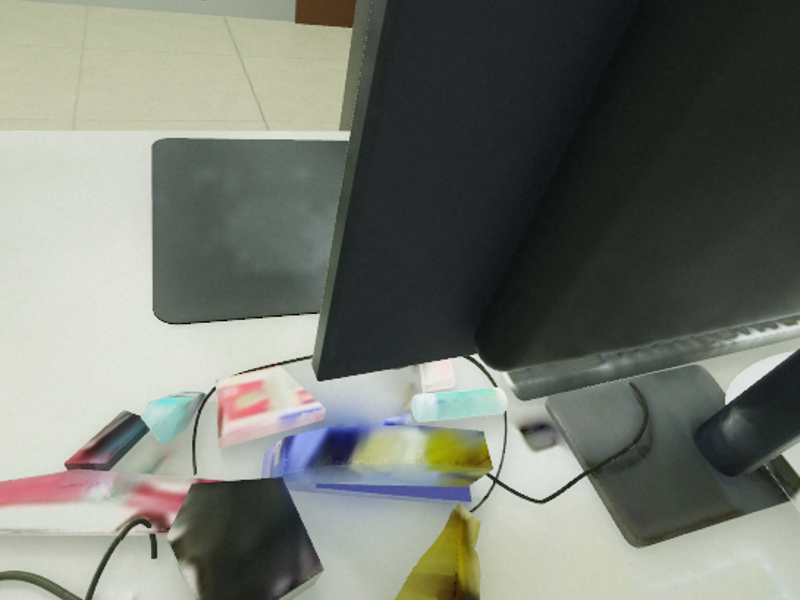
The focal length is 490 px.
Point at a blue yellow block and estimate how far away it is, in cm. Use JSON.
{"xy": [397, 473], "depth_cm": 28.4}
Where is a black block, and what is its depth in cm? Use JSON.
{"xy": [270, 561], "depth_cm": 25.3}
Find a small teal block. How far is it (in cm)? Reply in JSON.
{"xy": [176, 420], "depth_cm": 31.1}
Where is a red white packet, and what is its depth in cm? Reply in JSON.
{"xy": [238, 395], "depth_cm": 33.7}
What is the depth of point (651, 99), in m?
0.15
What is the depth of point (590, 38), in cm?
16.4
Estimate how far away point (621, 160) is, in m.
0.17
